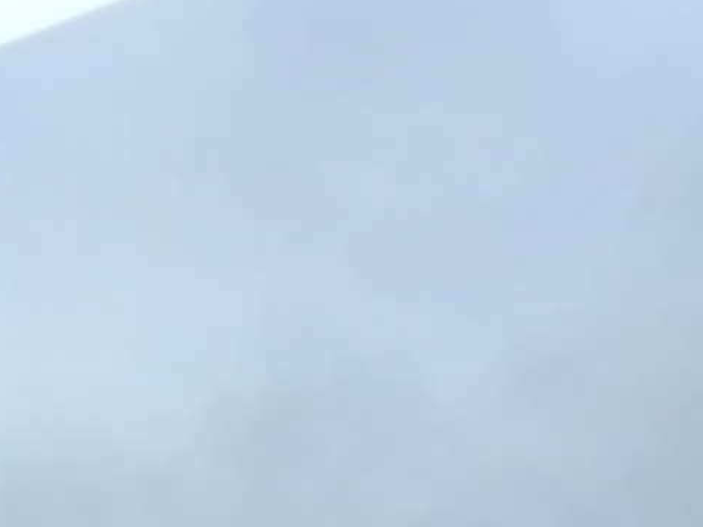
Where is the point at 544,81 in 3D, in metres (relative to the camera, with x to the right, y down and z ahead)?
(0.033, -0.029, 0.111)

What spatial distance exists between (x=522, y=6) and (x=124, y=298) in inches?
3.16

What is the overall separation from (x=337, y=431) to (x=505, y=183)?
0.158ft

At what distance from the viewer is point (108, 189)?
0.117 metres

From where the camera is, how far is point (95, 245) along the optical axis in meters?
0.115

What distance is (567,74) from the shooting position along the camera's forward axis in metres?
0.111

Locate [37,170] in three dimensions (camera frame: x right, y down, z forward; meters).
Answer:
(-0.048, -0.013, 0.119)

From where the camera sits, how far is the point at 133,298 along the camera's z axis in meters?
0.112

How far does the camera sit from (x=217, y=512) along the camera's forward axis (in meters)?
0.102

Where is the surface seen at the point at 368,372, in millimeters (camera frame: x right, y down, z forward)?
(3, 18, 104)

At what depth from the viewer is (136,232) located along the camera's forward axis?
0.115m

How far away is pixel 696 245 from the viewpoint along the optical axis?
0.331 ft

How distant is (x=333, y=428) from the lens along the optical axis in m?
0.102

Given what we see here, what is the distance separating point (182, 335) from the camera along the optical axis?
10.9cm
